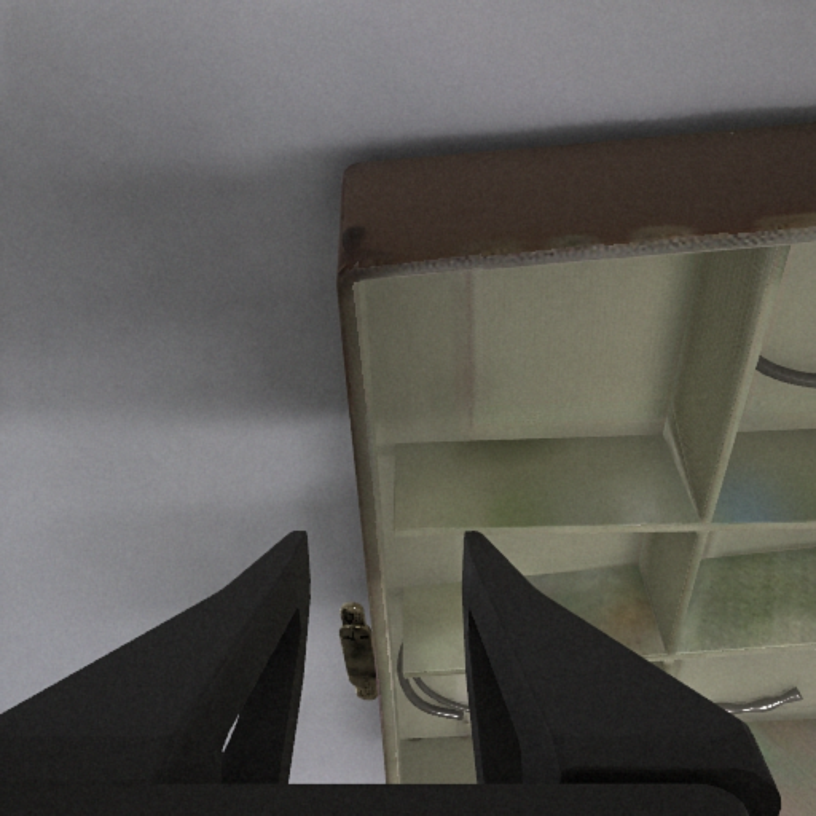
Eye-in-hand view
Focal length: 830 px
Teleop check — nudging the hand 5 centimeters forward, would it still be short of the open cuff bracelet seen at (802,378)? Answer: Yes.
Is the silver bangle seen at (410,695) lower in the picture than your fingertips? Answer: Yes.
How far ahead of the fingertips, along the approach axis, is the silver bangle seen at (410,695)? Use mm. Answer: About 96 millimeters.
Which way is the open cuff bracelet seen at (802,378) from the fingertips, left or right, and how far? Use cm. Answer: 10.9 centimeters to the right.
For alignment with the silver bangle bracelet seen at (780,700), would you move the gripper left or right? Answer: Right.
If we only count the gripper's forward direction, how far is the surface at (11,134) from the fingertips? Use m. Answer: About 0.073 meters.
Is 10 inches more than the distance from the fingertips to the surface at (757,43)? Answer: Yes.
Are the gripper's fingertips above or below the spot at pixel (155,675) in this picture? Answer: Above.
